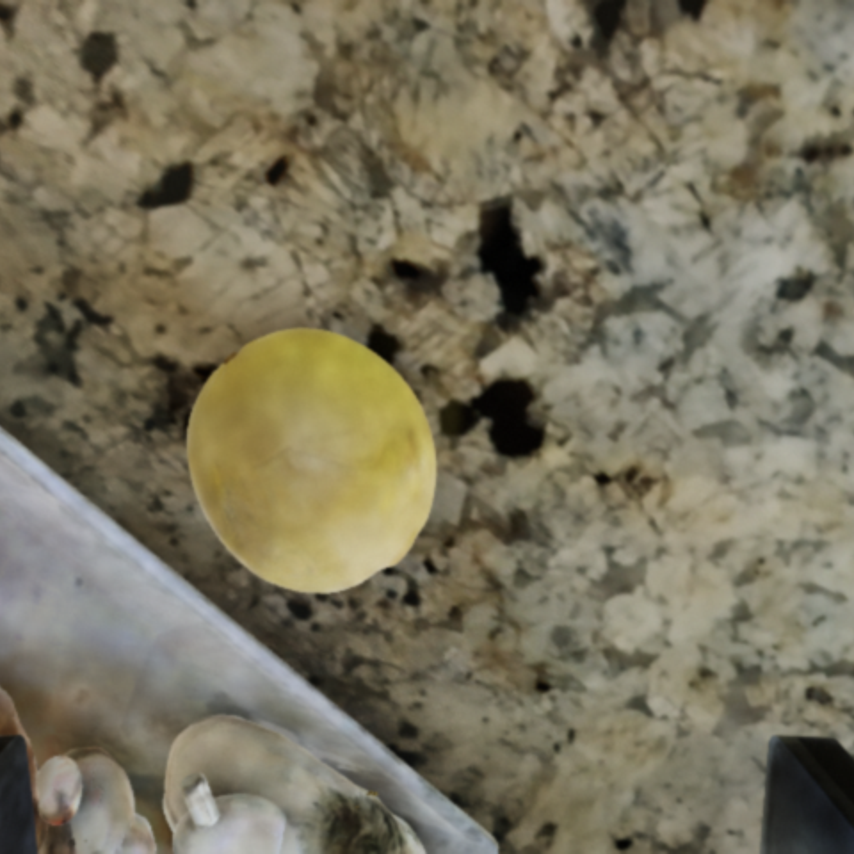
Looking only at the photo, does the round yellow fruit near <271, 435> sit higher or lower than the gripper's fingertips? higher
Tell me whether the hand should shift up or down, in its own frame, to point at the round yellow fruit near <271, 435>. up
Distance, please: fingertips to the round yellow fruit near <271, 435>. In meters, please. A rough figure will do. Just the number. 0.08
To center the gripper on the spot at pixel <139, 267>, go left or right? left
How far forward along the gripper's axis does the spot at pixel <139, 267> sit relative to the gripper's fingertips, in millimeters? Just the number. 120
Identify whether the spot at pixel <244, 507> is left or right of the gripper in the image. left
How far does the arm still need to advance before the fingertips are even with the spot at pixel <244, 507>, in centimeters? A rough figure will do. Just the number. 7
